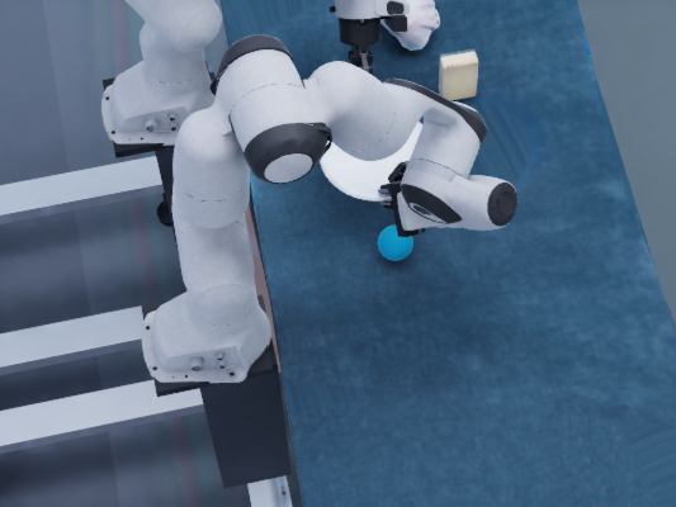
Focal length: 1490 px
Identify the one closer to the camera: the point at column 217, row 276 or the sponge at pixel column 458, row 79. The point at column 217, row 276.
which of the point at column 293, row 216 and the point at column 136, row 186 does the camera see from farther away The point at column 136, row 186.
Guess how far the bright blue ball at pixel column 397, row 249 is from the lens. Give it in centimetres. 263 cm.
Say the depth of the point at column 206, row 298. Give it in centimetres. 223 cm.
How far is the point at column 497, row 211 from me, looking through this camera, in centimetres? 232 cm.
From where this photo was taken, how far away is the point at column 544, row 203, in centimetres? 273 cm.
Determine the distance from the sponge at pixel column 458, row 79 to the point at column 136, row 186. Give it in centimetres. 93 cm.
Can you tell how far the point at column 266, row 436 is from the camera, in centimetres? 285 cm.
